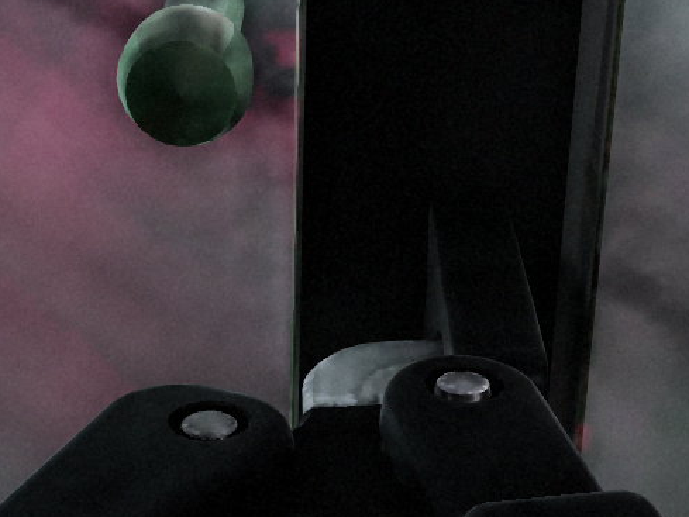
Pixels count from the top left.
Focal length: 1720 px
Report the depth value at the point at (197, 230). 16.1 cm
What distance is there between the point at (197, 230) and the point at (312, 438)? 3.8 cm
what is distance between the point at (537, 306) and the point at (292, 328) 3.6 cm
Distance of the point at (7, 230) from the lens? 16.1 cm
